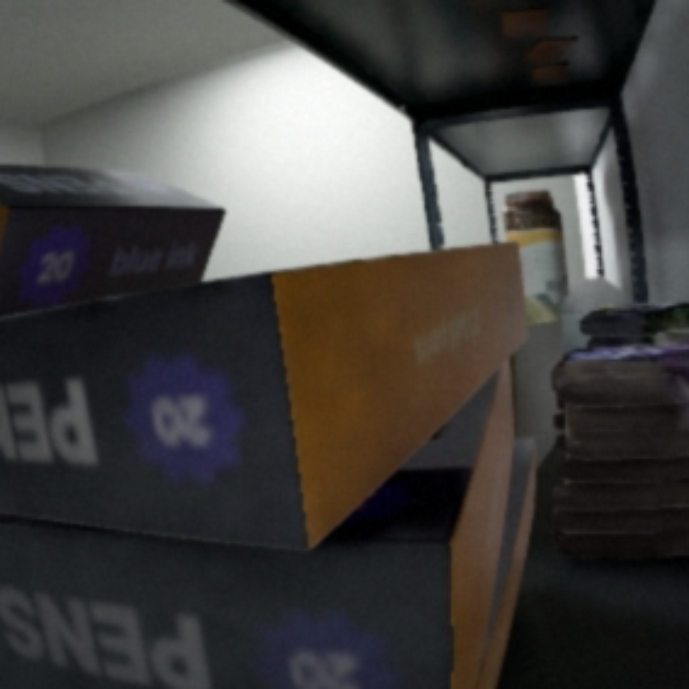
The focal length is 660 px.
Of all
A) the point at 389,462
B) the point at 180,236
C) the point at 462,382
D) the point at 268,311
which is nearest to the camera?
the point at 268,311

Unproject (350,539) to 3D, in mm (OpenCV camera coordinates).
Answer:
(1, 20, 65)

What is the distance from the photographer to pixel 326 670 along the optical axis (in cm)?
6.7

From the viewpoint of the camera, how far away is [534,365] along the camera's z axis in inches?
11.80

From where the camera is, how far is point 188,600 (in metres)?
0.071

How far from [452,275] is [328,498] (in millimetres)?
62

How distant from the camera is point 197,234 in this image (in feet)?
0.501

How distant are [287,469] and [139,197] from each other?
0.095 m

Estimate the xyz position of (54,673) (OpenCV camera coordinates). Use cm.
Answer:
(-4.1, 4.8, 8.0)

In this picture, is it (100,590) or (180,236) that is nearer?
(100,590)

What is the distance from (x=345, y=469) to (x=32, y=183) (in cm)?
8.7

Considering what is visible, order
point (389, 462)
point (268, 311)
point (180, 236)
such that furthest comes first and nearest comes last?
1. point (180, 236)
2. point (389, 462)
3. point (268, 311)

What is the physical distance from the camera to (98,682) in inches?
3.06

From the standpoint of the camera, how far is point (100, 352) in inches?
2.66

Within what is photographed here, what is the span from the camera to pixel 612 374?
0.229 metres

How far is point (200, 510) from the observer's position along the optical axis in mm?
66

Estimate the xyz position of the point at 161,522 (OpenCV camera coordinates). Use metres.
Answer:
(-0.020, 0.020, 0.068)

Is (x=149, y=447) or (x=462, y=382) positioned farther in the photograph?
(x=462, y=382)

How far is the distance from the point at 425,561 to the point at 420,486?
0.017 m

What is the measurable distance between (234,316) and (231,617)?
0.116ft

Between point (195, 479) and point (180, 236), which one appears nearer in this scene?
point (195, 479)

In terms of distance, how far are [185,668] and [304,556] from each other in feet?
0.080

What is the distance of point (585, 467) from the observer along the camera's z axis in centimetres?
22.7
